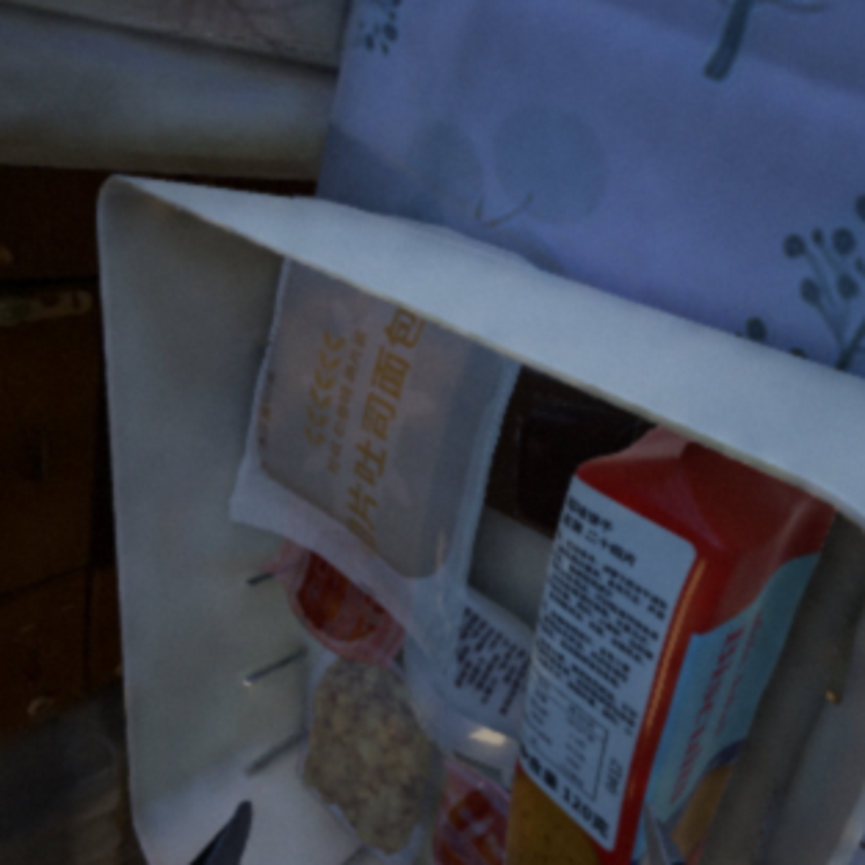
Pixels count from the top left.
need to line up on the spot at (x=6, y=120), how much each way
Translate 13.7 cm to the left and 11.0 cm up.
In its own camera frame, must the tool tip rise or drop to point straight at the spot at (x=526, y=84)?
In the picture, up.
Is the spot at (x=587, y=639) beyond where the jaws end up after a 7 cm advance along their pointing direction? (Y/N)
N.
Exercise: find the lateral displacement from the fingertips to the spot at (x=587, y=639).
From here, 2.6 cm to the right.
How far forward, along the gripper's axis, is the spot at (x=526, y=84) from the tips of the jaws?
Around 14.2 cm forward.
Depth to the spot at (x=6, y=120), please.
18.9 cm.
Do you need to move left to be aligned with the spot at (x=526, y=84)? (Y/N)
N.
